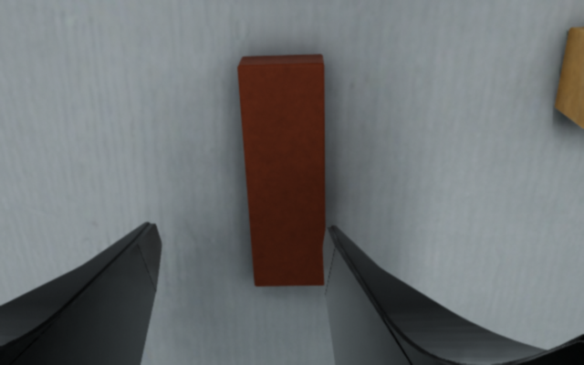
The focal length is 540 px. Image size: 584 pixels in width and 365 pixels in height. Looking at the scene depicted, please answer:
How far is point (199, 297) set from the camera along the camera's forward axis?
23.9 centimetres

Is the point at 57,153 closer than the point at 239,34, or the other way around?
the point at 239,34

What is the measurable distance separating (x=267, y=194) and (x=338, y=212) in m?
0.035

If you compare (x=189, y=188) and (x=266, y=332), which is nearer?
(x=189, y=188)

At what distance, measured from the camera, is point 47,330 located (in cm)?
8.0

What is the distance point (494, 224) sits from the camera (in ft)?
0.720

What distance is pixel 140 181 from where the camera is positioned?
0.214m

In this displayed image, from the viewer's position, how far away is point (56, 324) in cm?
8.3

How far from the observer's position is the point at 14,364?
7.1 cm

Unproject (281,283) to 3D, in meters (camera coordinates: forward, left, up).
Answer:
(0.216, 0.004, -0.041)

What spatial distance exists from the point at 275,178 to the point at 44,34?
0.314 ft

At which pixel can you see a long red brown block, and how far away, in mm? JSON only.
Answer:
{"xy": [281, 85], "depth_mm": 180}

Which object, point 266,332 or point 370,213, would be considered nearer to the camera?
point 370,213

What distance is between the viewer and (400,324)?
81 millimetres

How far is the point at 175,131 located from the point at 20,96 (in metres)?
0.058

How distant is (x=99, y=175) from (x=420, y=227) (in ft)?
0.431

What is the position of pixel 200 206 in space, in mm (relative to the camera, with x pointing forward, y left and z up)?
(219, 37, -10)

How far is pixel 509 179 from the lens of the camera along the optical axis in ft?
0.690
